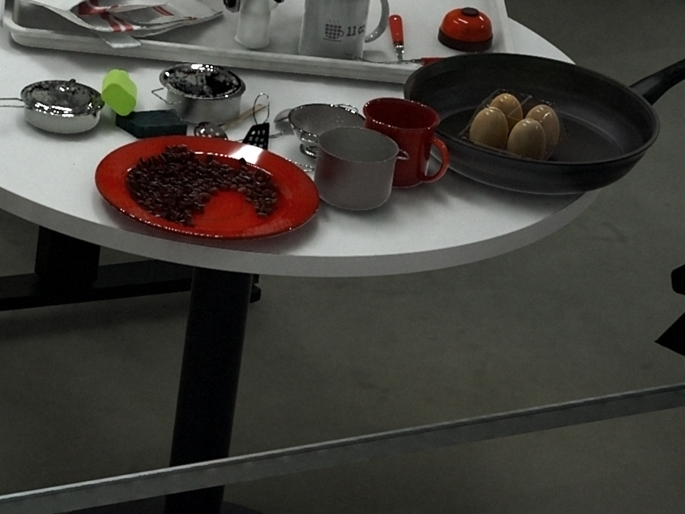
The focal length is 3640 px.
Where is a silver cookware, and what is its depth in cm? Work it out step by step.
Location: (210, 86)
Endpoints: (159, 81), (240, 81)
Span in the image = 240 - 159 = 81 px
True span ≈ 10.0 cm
Distance from the camera = focal length · true span / span in the image = 3640 · 10.0 / 81 = 449.4 cm
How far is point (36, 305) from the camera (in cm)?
534.0
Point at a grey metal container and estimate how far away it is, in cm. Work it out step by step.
Location: (363, 168)
Endpoints: (313, 146), (391, 187)
Span in the image = √((391 - 313)² + (187 - 146)²) = 88 px
True span ≈ 10.1 cm
Distance from the camera = focal length · true span / span in the image = 3640 · 10.1 / 88 = 417.8 cm
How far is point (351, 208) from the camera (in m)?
4.201
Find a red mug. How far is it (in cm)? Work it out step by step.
Location: (406, 122)
Endpoints: (395, 98), (417, 184)
Span in the image = √((417 - 395)² + (184 - 98)²) = 89 px
True span ≈ 11.0 cm
Distance from the camera = focal length · true span / span in the image = 3640 · 11.0 / 89 = 449.9 cm
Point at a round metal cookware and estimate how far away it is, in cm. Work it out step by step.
Location: (68, 94)
Endpoints: (21, 98), (100, 98)
Span in the image = 100 - 21 = 79 px
True span ≈ 9.6 cm
Distance from the camera = focal length · true span / span in the image = 3640 · 9.6 / 79 = 442.3 cm
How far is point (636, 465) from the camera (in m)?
5.217
